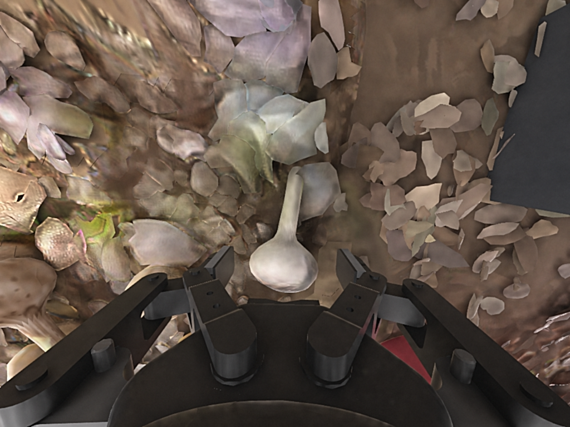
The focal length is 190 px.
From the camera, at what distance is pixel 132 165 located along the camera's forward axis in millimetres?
149

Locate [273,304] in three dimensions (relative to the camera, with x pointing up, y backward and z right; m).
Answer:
(-0.038, -0.079, -0.005)

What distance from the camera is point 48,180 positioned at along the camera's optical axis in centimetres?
13.8

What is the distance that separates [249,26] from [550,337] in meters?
0.471

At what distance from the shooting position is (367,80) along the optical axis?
0.148 metres

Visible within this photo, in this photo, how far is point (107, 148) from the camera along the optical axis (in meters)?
0.140

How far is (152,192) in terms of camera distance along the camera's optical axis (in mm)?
153

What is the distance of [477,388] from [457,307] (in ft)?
0.726

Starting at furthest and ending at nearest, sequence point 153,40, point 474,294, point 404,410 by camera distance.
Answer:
point 474,294
point 153,40
point 404,410

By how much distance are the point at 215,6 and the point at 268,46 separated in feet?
0.111

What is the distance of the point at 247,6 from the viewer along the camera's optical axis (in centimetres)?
11.0

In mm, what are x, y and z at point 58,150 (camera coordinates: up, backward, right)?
(39, -118, -140)

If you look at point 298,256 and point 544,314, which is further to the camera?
point 544,314

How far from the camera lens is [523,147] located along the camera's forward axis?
0.497ft

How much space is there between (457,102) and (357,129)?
0.302ft

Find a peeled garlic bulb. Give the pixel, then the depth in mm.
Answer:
(276, 257), 135 mm

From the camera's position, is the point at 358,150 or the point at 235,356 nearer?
the point at 235,356

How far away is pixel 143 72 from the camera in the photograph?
127 mm
